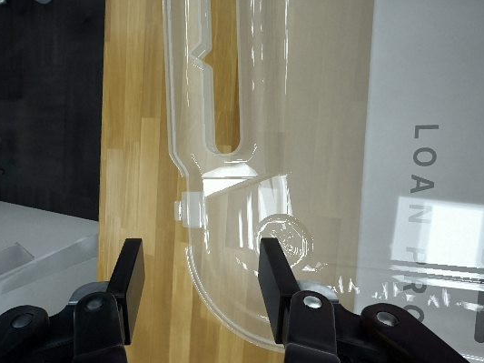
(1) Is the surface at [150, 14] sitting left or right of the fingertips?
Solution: left
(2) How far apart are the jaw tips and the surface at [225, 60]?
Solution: about 23.8cm
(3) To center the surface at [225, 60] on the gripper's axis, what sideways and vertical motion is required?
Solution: right by 2.6cm and up by 8.6cm
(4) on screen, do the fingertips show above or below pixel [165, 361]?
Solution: above
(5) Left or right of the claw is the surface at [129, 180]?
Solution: left
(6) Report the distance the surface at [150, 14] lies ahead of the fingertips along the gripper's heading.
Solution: about 28.2cm
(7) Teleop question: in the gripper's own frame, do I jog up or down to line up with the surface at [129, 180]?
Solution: down
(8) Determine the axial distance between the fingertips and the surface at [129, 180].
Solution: about 24.5cm
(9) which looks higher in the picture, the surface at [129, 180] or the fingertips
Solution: the surface at [129, 180]
